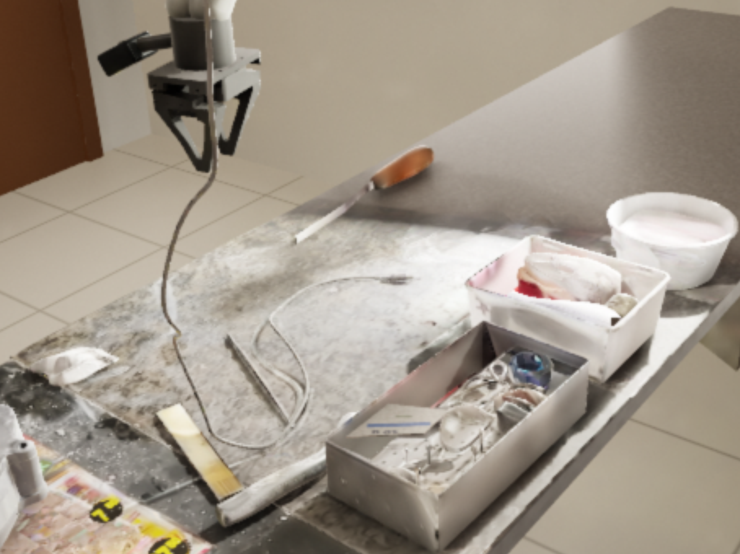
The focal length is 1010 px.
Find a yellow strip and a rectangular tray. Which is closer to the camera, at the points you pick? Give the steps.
Yellow strip: pixel (215, 479), depth ≈ 76.7 cm
Rectangular tray: pixel (437, 525), depth ≈ 68.1 cm
Compare the depths: 68.1 < 76.7
Closer to the camera: rectangular tray
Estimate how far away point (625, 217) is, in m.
1.053
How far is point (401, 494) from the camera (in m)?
0.693
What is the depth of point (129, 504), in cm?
74.8
